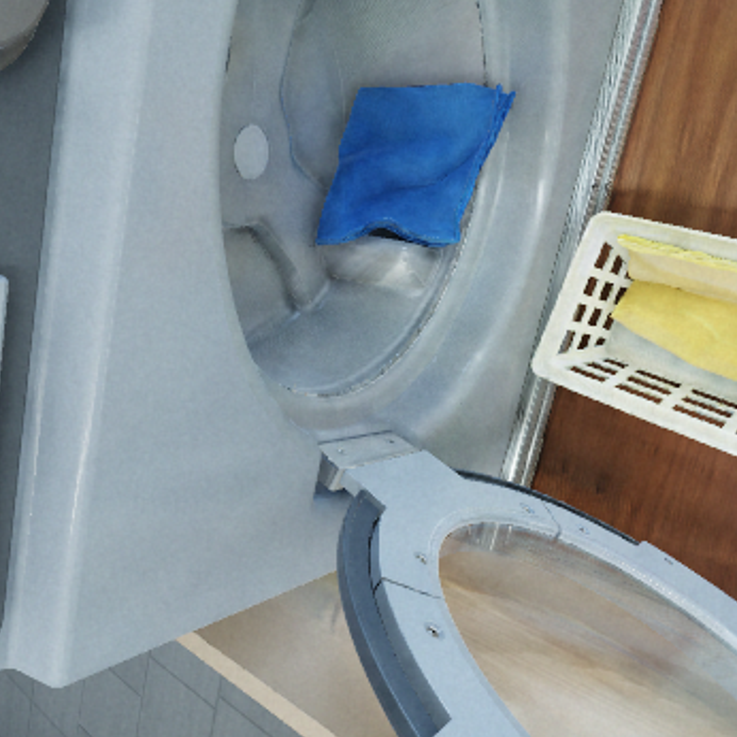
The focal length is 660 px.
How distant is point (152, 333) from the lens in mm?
181

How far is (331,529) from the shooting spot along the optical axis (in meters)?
0.296

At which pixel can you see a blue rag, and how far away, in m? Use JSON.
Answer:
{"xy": [390, 137], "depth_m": 0.417}

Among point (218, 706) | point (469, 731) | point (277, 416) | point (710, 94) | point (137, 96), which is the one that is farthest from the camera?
point (218, 706)

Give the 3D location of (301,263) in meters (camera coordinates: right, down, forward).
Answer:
(-0.047, -0.064, 0.412)

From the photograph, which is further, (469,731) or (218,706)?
(218,706)

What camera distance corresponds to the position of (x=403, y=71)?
0.409m

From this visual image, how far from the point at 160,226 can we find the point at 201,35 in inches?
2.01

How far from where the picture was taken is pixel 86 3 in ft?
0.524

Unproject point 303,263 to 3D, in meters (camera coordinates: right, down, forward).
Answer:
(-0.046, -0.065, 0.414)

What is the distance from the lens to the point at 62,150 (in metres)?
0.163

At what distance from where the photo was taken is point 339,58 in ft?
1.360

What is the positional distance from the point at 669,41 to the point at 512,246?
16.5 centimetres

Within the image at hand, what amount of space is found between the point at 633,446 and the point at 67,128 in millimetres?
407

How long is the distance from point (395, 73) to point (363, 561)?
0.301 m

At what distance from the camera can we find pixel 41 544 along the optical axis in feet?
0.581

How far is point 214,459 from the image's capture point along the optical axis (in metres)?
0.217

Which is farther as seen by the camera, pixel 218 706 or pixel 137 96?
pixel 218 706
